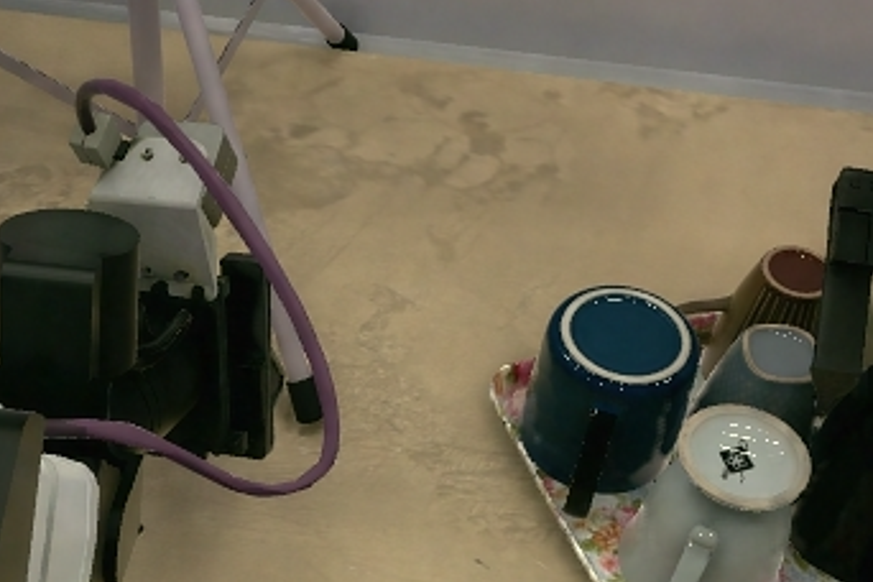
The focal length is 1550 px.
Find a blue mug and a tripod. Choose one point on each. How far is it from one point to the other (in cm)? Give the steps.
Blue mug: pixel (629, 391), depth ≈ 81.3 cm
Tripod: pixel (197, 42), depth ≈ 85.6 cm
Offset across the image ≈ 30.1 cm
Depth offset = 85.6 − 81.3 = 4.3 cm
Distance = √(offset across the image² + depth offset²) = √(30.1² + 4.3²) = 30.4 cm
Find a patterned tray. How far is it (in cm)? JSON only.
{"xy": [511, 381], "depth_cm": 91.9}
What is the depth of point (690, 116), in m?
1.09
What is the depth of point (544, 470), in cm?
88.0
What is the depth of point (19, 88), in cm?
108.6
